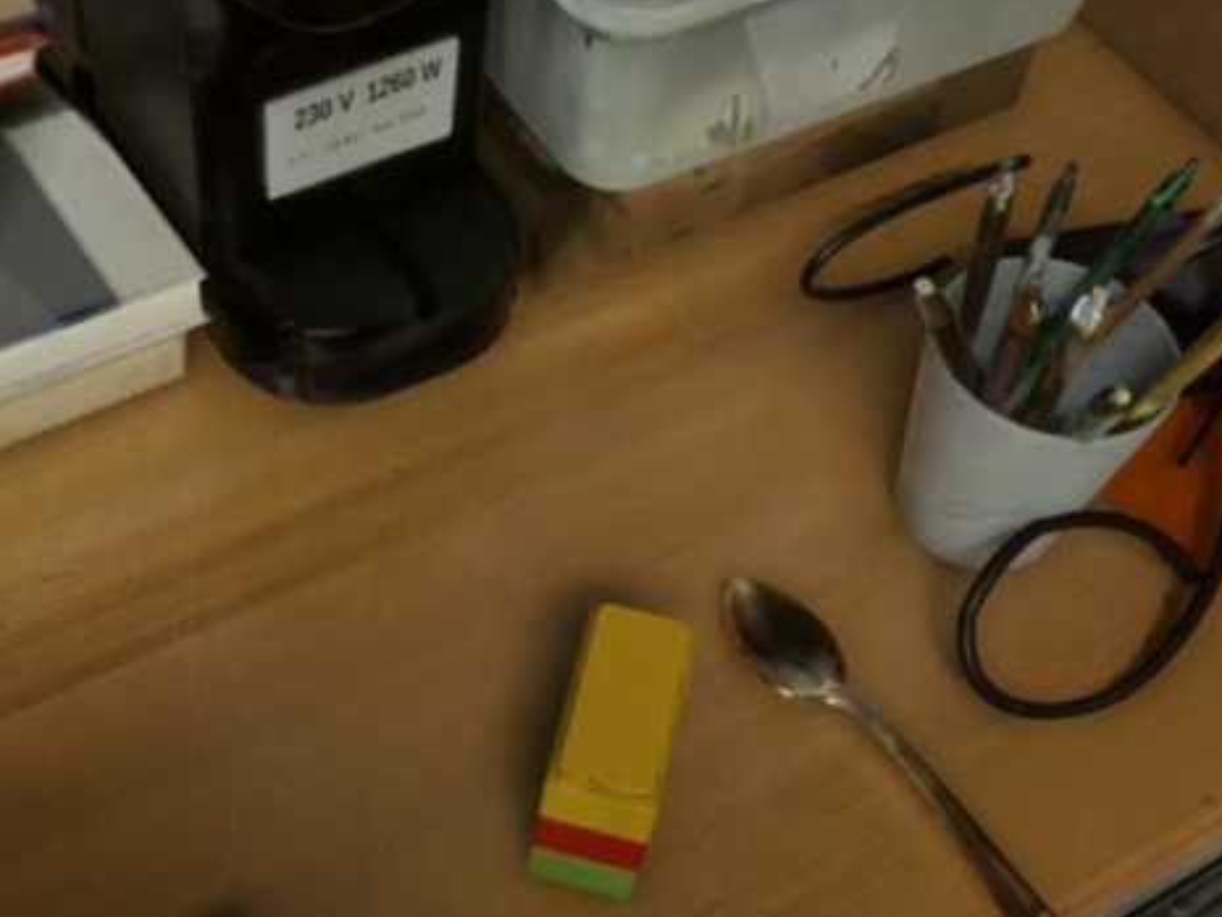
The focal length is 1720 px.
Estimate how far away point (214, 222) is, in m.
0.58
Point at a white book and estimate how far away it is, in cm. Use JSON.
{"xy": [38, 161], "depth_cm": 60.6}
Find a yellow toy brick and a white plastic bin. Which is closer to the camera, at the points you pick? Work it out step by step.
Yellow toy brick: at (587, 781), depth ≈ 46.8 cm
White plastic bin: at (771, 38), depth ≈ 57.9 cm
Compare the depths: 46.8 < 57.9
Closer: yellow toy brick
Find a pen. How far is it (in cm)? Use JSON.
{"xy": [1084, 316], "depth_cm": 46.6}
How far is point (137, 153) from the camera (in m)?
0.62
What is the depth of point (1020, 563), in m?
0.59
